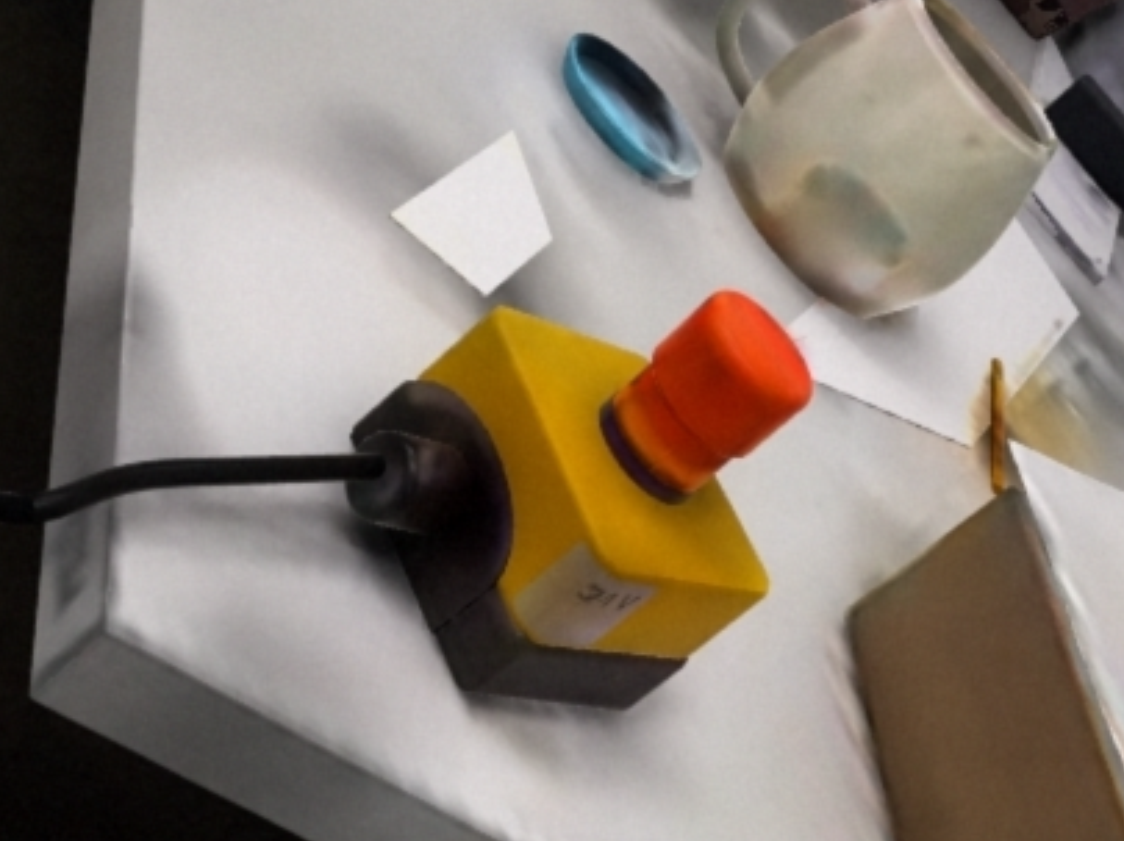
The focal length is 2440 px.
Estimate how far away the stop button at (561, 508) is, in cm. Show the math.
Physical span ~ 11.8 cm
Edge pixels: (424, 621), (782, 330)
Apparent span = sqrt((782 - 424)**2 + (621 - 330)**2) = 461 px
Distance = focal length * physical span / apparent span = 2440 * 11.8 / 461 = 62.5 cm
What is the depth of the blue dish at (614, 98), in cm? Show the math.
Physical span ~ 7.1 cm
Edge pixels: (566, 48), (695, 177)
Apparent span = sqrt((695 - 566)**2 + (177 - 48)**2) = 182 px
Distance = focal length * physical span / apparent span = 2440 * 7.1 / 182 = 95.2 cm
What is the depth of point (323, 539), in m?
0.60
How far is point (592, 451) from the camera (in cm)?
61.8
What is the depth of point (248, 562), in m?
0.57
